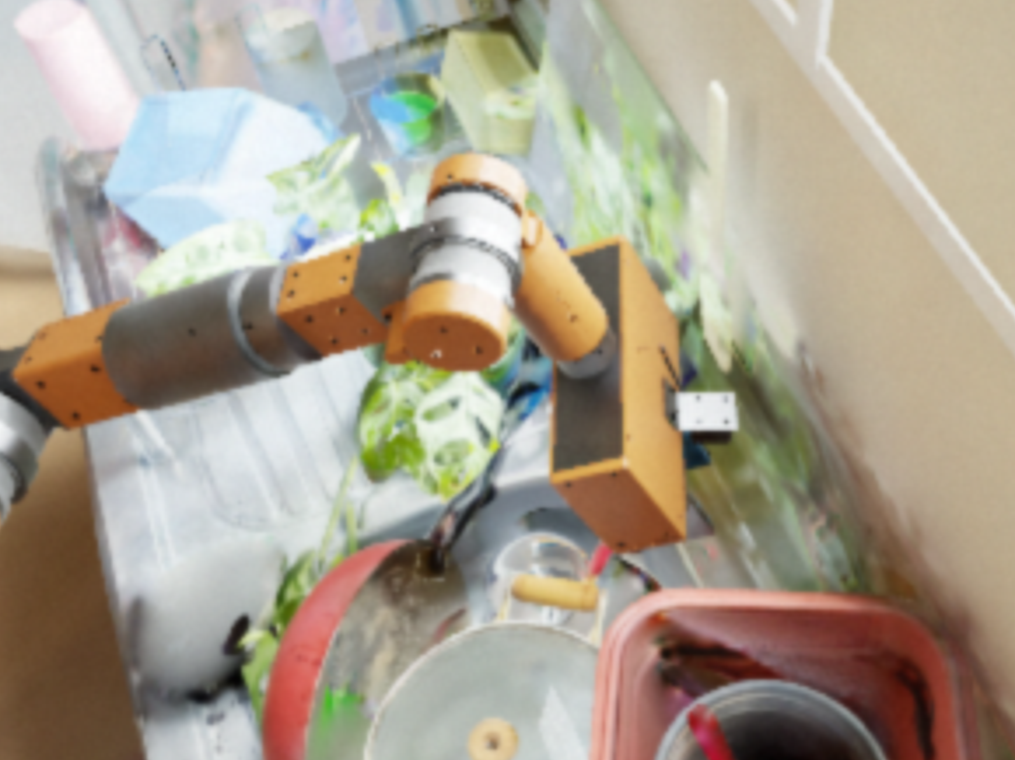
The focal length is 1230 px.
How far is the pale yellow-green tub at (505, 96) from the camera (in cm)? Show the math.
Physical size: about 14.3 cm
Edges: (490, 17), (490, 154)
Apparent size = 154 - 17 = 137 px
Depth = focal length * physical size / apparent size = 1230 * 14.3 / 137 = 128.4 cm
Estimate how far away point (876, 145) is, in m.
0.607
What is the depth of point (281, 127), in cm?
105.7
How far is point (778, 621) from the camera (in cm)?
76.9
